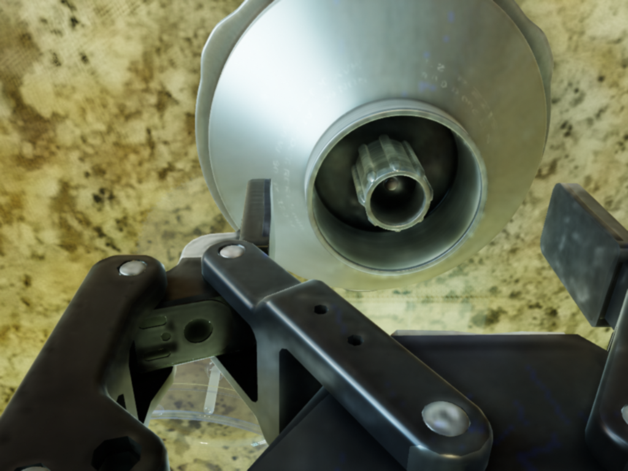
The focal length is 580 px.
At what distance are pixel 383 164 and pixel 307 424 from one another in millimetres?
109

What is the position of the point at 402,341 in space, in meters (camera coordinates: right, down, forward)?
(0.015, 0.018, 0.095)

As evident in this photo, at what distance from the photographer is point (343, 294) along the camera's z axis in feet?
0.961

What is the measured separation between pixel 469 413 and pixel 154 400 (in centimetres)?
6.4

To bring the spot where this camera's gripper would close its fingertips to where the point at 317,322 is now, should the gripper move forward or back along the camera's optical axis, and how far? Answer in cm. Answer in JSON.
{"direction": "back", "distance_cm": 8.1}

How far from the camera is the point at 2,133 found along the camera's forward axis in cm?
24.9

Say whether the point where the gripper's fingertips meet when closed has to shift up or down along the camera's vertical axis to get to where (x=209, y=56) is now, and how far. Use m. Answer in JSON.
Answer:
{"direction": "up", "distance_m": 0.054}

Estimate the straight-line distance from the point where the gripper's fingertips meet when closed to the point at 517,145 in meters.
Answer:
0.056

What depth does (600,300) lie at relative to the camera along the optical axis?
13.2 cm

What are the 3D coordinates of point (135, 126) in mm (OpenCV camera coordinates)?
(-78, -47, 250)

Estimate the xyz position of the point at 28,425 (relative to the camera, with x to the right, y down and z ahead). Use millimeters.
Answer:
(-37, 24, 74)

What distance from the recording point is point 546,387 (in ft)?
0.280

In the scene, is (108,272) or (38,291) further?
(38,291)

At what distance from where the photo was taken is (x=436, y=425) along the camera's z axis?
6.9 cm

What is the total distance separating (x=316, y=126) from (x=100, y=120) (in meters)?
0.118

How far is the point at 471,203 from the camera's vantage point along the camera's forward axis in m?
0.183

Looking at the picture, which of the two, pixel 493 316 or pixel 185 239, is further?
pixel 493 316

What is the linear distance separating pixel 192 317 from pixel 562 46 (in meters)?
0.203

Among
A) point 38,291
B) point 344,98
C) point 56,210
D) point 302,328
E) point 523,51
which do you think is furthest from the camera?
point 38,291

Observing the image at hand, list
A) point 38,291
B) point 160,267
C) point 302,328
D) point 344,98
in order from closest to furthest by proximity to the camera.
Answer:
1. point 302,328
2. point 160,267
3. point 344,98
4. point 38,291

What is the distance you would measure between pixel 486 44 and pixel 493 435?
0.144m

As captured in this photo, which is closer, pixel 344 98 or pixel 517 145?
pixel 344 98

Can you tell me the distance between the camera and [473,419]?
71mm

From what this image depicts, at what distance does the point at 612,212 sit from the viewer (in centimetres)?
27.5

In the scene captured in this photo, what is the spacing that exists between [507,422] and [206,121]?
0.170 meters

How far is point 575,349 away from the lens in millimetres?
94

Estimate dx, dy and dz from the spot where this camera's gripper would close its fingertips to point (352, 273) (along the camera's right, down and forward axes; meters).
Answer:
(-0.013, 0.025, 0.049)
